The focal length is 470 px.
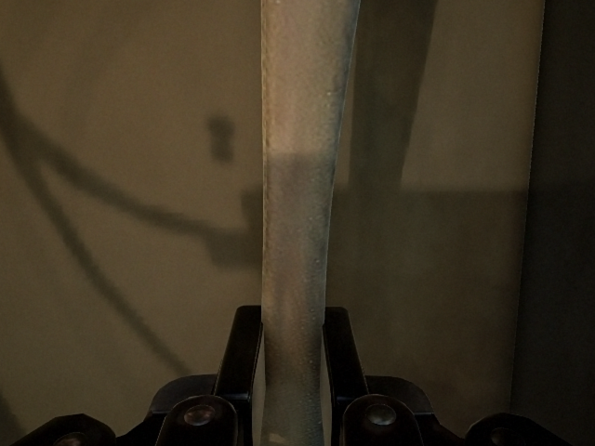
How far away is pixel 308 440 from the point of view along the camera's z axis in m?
0.13

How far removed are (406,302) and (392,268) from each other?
0.02 m

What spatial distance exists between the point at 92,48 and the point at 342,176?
83 mm

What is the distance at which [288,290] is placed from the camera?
0.10m

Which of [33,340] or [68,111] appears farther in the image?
[33,340]

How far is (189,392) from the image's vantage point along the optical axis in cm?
8.9

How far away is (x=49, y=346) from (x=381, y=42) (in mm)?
156

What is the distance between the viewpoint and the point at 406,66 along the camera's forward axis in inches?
5.62

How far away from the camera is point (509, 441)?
0.226 ft

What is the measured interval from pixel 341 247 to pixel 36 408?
0.445ft

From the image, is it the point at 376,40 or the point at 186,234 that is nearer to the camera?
the point at 376,40

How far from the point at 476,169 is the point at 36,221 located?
147 millimetres

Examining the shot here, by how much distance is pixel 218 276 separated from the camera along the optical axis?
0.550 ft

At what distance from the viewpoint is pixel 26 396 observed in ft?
0.59

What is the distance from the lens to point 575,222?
5.74 inches

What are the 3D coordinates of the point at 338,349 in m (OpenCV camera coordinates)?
(0.009, 0.026, 0.098)

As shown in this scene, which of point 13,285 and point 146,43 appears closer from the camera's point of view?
point 146,43

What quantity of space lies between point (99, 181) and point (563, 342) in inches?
6.55

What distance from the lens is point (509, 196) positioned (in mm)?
168

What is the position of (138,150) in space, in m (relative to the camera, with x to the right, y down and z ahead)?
(-0.049, -0.022, 0.144)

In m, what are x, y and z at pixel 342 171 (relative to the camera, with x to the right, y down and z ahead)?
(0.015, -0.017, 0.156)
